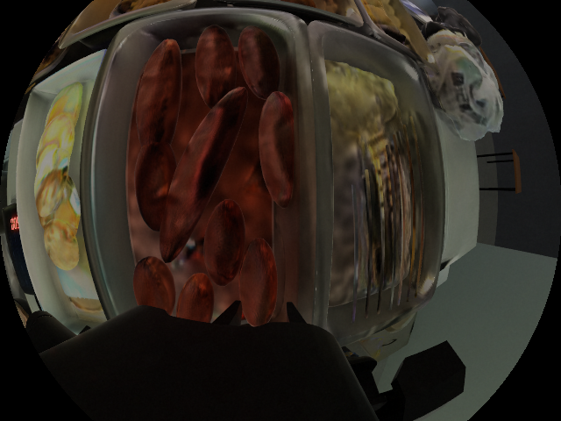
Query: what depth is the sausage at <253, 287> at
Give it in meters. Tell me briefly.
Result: The sausage at <253, 287> is at a depth of 0.136 m.
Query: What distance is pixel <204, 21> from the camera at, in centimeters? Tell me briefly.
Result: Measured from the camera, pixel <204, 21> is 10.2 cm away.
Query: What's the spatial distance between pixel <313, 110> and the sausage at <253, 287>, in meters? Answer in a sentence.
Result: Between pixel <313, 110> and the sausage at <253, 287>, the distance is 0.137 m.
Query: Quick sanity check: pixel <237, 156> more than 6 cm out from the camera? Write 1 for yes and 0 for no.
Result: 1
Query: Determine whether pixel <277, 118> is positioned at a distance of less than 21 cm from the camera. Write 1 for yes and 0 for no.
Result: 1
